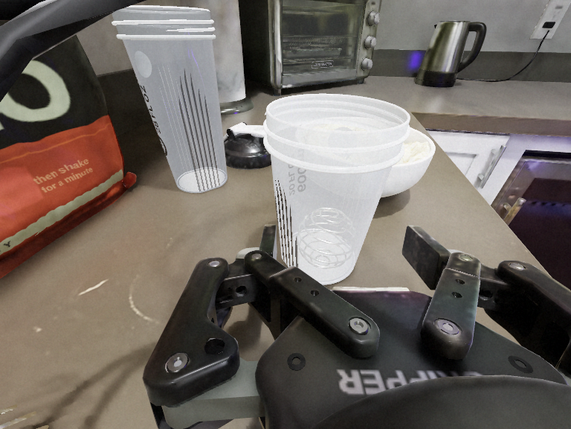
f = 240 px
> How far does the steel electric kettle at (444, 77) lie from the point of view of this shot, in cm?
89.5
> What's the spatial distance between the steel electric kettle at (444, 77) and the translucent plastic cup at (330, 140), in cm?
107.0
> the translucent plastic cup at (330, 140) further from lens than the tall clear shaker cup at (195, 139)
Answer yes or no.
no
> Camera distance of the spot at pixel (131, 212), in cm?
28.4
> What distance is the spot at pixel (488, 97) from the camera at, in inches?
30.8
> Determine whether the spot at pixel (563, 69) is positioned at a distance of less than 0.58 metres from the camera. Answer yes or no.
no
